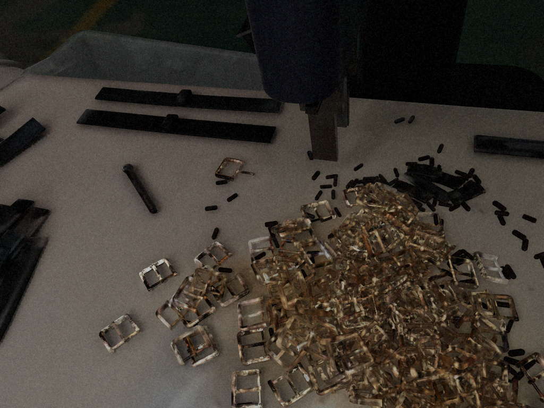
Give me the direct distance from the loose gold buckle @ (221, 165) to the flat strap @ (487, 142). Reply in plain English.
It comes to 227 mm.
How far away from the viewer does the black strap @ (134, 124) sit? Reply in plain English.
It's 477 mm away.
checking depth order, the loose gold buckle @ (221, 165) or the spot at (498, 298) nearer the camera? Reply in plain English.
The nearer one is the spot at (498, 298).
